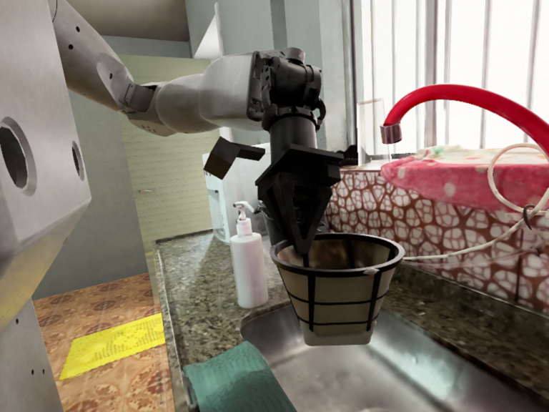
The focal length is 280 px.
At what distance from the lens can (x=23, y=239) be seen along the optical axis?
0.341 feet

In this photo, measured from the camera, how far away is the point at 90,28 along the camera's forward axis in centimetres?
45.0

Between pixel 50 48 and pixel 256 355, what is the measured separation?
48.7 centimetres

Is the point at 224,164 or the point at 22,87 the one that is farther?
the point at 224,164

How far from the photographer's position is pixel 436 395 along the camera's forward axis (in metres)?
0.496

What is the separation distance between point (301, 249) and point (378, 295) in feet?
0.304

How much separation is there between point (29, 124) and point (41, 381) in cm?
22.3

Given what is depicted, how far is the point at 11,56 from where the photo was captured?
0.409ft

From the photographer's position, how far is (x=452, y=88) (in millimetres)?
322

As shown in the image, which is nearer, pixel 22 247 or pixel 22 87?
pixel 22 247

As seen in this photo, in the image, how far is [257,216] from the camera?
1.101 metres

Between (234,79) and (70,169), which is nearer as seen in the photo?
(70,169)

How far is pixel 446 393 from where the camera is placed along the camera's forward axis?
0.485 meters

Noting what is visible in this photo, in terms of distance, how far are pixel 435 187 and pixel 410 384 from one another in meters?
0.392

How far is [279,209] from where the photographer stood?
310 mm

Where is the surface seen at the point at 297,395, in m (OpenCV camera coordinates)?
(0.044, 0.370, 0.539)

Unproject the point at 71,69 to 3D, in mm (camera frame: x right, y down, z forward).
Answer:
(-325, -219, 441)

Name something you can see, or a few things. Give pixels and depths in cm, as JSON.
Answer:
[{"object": "red tap", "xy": [542, 139], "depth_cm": 29.5}, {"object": "white soap pump bottle", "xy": [244, 270], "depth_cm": 61.0}, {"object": "mesh filter basket", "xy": [322, 287], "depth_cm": 21.5}]
